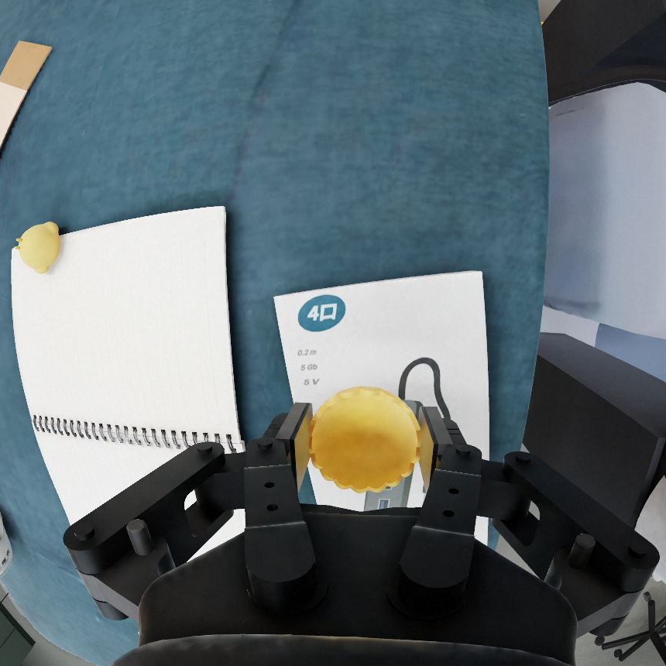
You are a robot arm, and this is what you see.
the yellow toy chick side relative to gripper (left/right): left
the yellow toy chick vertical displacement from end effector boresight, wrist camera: 9.6 cm up
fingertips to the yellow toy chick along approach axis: 5.1 cm
